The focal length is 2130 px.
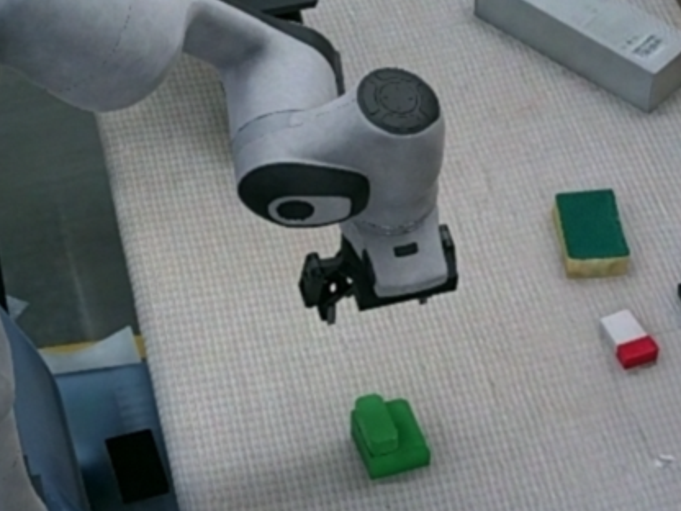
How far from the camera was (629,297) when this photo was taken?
7.459 ft

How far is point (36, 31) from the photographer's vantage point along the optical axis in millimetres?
1552

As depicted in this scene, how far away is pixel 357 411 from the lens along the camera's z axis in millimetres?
2099

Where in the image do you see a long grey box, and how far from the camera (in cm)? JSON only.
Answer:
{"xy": [627, 69], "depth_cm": 243.9}

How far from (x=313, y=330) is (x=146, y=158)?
1.037 ft

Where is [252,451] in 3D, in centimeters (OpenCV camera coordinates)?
(-8.8, 19.6, 212.9)

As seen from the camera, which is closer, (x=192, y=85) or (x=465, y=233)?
(x=465, y=233)

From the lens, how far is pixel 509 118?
8.061 feet

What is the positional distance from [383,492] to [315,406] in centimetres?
12.6

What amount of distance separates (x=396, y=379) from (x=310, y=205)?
46.0 centimetres

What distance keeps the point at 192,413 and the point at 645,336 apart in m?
0.476

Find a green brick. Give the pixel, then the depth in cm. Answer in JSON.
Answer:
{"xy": [375, 423], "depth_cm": 208.6}

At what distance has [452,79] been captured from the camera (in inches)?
98.47

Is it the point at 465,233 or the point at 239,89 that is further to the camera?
the point at 465,233

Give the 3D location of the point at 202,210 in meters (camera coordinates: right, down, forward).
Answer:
(-0.153, -0.050, 2.353)

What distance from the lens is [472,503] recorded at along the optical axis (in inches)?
82.37

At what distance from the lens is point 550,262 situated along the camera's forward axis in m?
2.307

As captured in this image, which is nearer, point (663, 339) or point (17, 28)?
point (17, 28)

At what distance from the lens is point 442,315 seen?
7.403ft
